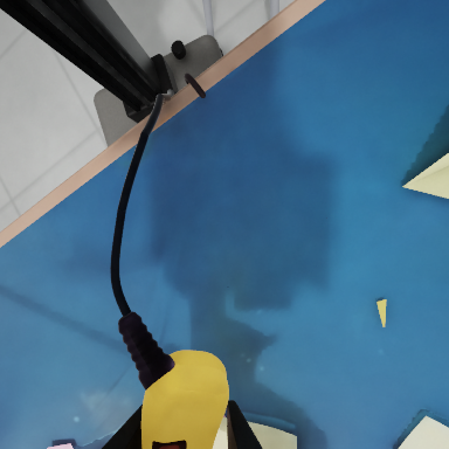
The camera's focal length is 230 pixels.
* **in-plane offset from the gripper's centerline to the black power cord at column 132, row 175:** Left: 24 mm; up: 96 mm.
* **remaining gripper advance to the black power cord at column 132, row 175:** 10 mm.
